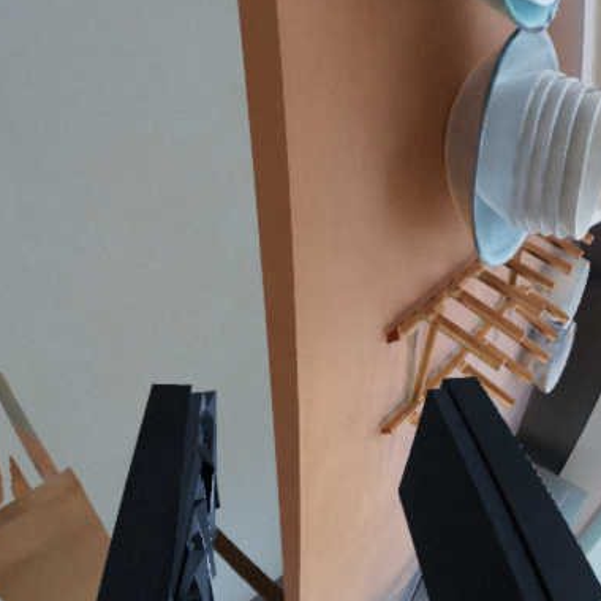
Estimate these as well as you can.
Question: Please identify which of pixel column 503, row 230 and the small white bowl at column 597, row 122 is nearest the camera.
[a] pixel column 503, row 230 [b] the small white bowl at column 597, row 122
Answer: [b] the small white bowl at column 597, row 122

Question: Please identify which of the wooden plate rack at column 527, row 307 and pixel column 578, row 173 is nearest the camera.
[a] the wooden plate rack at column 527, row 307 [b] pixel column 578, row 173
Answer: [b] pixel column 578, row 173

Question: Please identify which of pixel column 560, row 102 and pixel column 546, row 345 is nearest the camera.
[a] pixel column 560, row 102 [b] pixel column 546, row 345
Answer: [a] pixel column 560, row 102

Question: Please identify which of pixel column 533, row 8 and pixel column 470, row 427 is nearest the camera.
[a] pixel column 533, row 8 [b] pixel column 470, row 427
Answer: [b] pixel column 470, row 427

Question: How far off is pixel column 476, row 457 from whoever took this picture?
[a] 6.7 cm [b] 3.5 cm
Answer: [a] 6.7 cm

Question: Report the point-to-point distance between the small white bowl at column 597, row 122 and the wooden plate rack at column 527, row 307.
[a] 7.4 cm [b] 1.8 cm [c] 15.0 cm [d] 3.6 cm
Answer: [c] 15.0 cm

